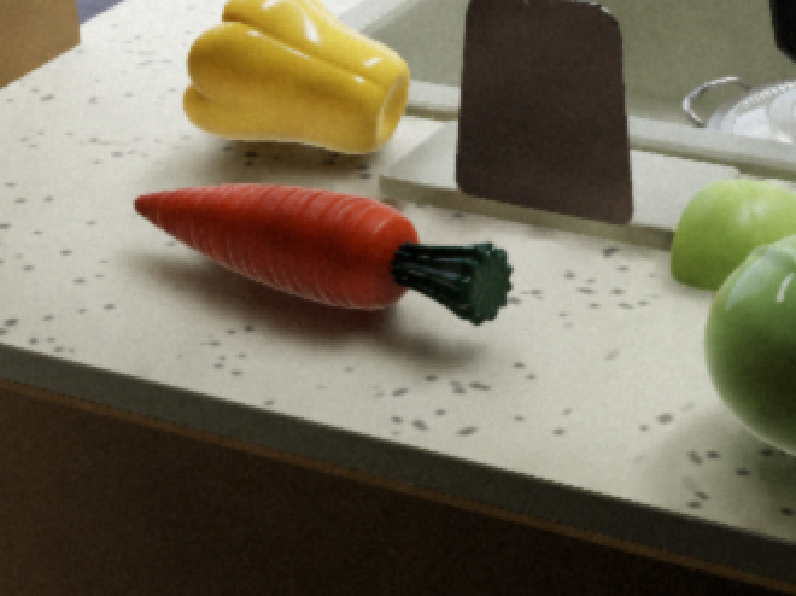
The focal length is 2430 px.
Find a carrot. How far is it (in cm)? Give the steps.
Position in the image: (322, 264)
Edges: (309, 299), (336, 193)
Apparent span = sqrt((336 - 309)^2 + (299 - 193)^2) = 109 px
Real span: about 2.9 cm
Distance = focal length * real span / apparent span = 2430 * 2.9 / 109 = 64.7 cm
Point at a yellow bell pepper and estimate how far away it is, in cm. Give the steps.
Position in the image: (281, 71)
Edges: (188, 52), (409, 79)
Apparent span = sqrt((409 - 188)^2 + (79 - 52)^2) = 223 px
Real span: about 6.7 cm
Distance = focal length * real span / apparent span = 2430 * 6.7 / 223 = 73.0 cm
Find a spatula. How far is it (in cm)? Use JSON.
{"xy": [522, 73], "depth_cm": 54.7}
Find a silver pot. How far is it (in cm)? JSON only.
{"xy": [715, 124], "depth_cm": 79.1}
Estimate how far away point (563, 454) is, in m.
0.58
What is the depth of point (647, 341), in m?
0.63
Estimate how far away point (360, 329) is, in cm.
64.2
